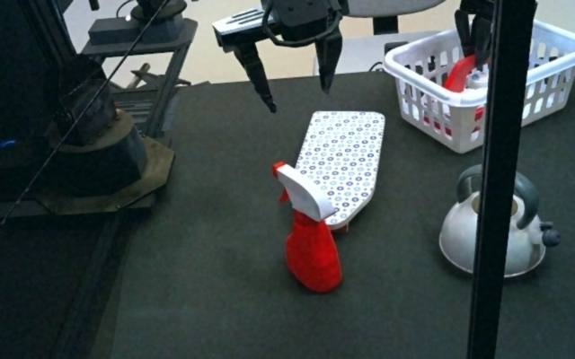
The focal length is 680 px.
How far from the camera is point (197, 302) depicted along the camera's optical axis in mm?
817

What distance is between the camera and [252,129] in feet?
3.719

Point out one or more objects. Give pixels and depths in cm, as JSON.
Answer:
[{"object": "red spray bottle", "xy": [315, 246], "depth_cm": 77.6}, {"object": "white basket", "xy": [468, 104], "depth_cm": 92.6}]

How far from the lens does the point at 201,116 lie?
3.903 feet

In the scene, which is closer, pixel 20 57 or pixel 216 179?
pixel 216 179

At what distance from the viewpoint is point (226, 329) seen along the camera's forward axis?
0.776 m

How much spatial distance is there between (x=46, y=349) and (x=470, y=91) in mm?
698

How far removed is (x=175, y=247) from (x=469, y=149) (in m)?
0.450

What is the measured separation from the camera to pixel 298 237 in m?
0.781

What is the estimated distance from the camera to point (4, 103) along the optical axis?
1.117m

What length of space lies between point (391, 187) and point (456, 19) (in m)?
0.276

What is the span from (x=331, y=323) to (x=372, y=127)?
1.203 feet

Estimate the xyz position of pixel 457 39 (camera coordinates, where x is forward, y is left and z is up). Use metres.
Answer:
(1.109, -0.278, 0.229)

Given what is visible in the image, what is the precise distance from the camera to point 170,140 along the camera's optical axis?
42.82 inches

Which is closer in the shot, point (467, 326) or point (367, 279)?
point (467, 326)

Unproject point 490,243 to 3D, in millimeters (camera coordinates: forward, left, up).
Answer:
(513, -153, -49)

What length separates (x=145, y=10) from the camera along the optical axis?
1356mm

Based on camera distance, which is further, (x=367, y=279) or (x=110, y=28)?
(x=110, y=28)
